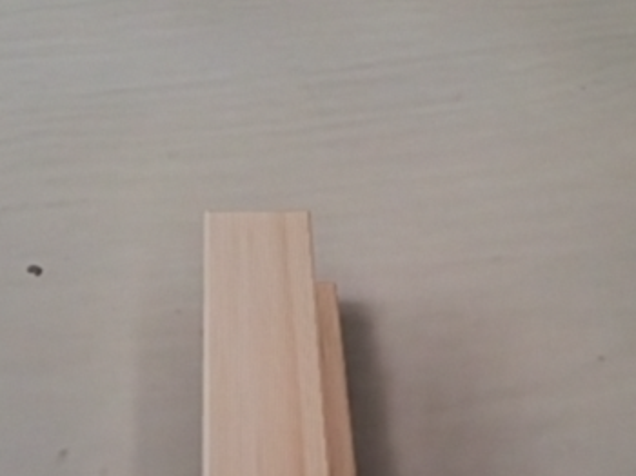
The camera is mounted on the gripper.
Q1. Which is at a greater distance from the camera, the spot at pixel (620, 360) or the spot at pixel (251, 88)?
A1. Looks like the spot at pixel (251, 88).

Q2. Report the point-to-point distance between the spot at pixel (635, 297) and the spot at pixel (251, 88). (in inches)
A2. Close to 4.7 in.

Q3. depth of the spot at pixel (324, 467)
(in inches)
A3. The camera is 2.9 in from the spot at pixel (324, 467).

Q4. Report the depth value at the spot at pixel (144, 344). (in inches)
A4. Close to 5.3 in.

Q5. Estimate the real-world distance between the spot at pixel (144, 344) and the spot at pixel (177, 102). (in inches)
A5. Estimated: 3.1 in.

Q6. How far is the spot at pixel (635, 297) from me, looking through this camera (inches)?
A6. Roughly 6.4 in.

